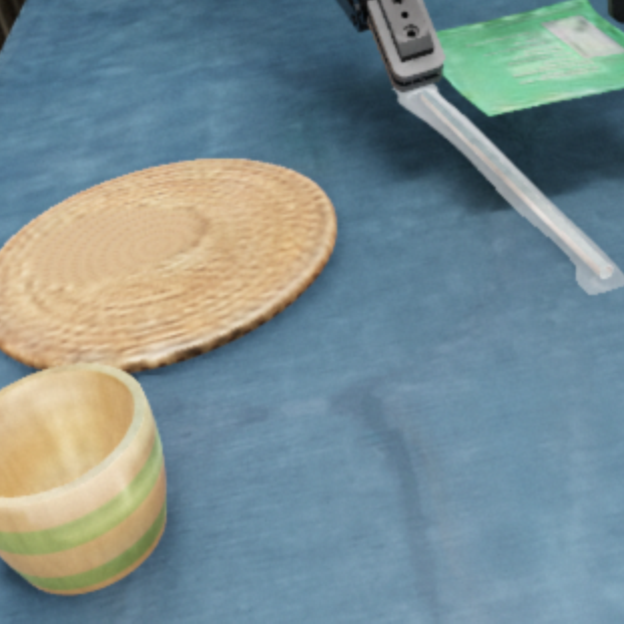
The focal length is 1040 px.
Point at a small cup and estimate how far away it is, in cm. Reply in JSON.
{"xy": [61, 442], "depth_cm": 33.1}
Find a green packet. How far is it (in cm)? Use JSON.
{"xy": [480, 69], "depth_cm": 43.0}
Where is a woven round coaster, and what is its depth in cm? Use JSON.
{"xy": [49, 289], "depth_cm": 43.8}
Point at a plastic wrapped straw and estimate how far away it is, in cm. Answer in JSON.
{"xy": [500, 171], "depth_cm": 46.1}
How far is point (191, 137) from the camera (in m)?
0.553
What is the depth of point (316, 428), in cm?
35.1
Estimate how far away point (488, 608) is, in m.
0.281
